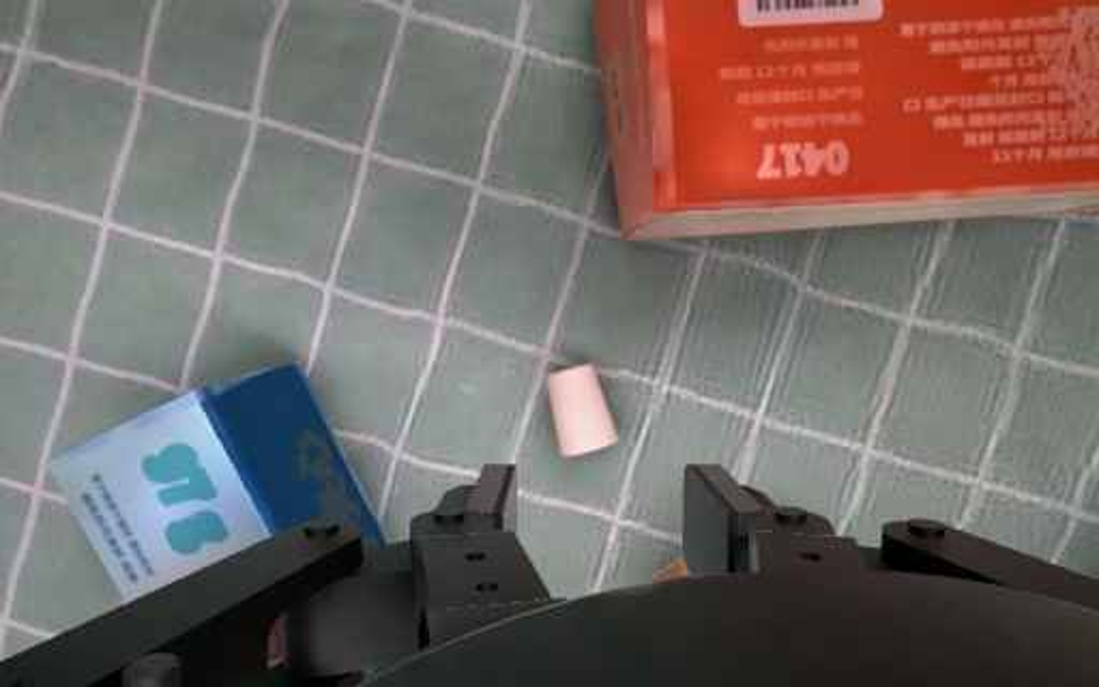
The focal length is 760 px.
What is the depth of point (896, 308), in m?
0.257
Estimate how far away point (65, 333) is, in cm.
25.6
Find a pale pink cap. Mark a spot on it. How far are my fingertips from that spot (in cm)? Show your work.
Where the fingertips would meet: at (601, 518), depth ~ 15.7 cm
Pale pink cap: at (567, 398), depth ~ 24.1 cm
Forward = object depth - fingertip depth = 24.1 - 15.7 = 8.4 cm
Right of the fingertips ~ -0.5 cm
Down from the fingertips ~ -1.9 cm
Distance = sqrt(forward**2 + right**2 + down**2) = sqrt(8.4**2 + (-0.5)**2 + (-1.9)**2) = 8.6 cm
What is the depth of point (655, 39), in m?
0.207
